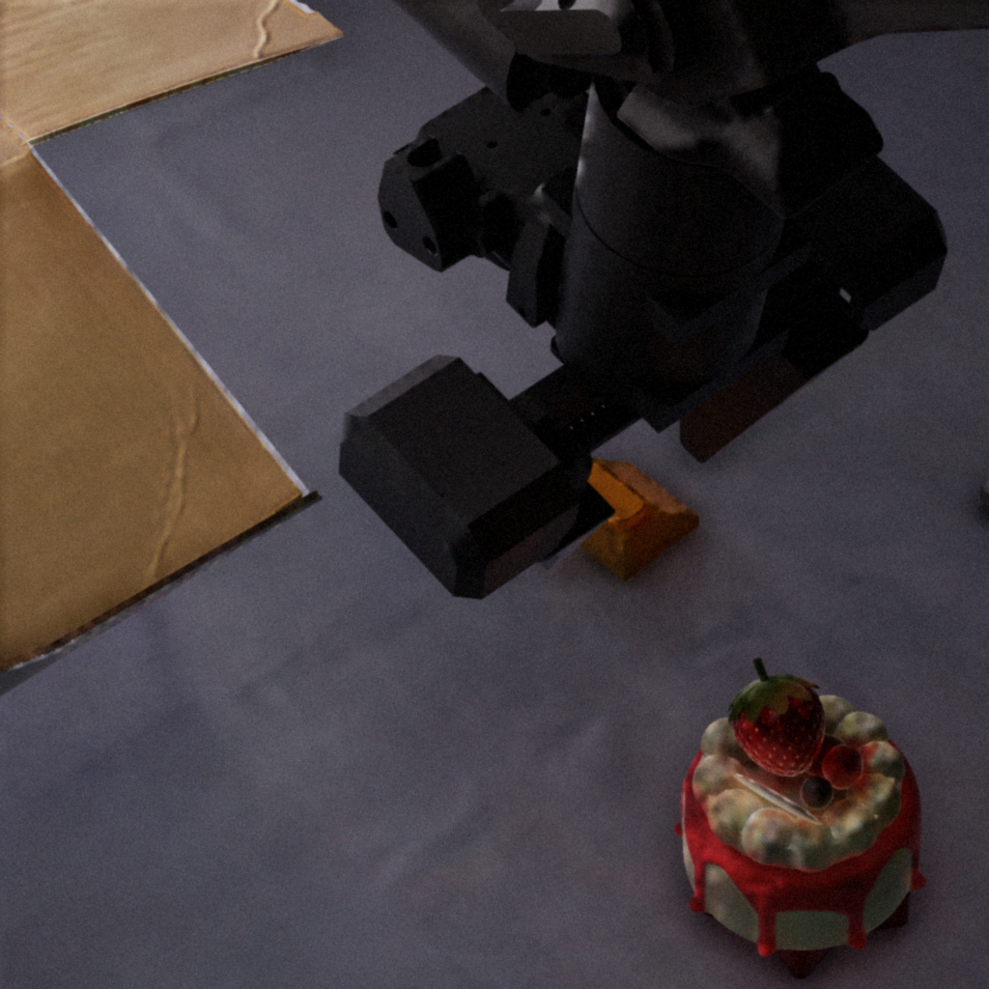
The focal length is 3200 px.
- I'd like to know the width of the strawberry cake located at 805,788.
a: 30.6 cm
b: 6.9 cm
c: 14.5 cm
d: 64.6 cm
- b
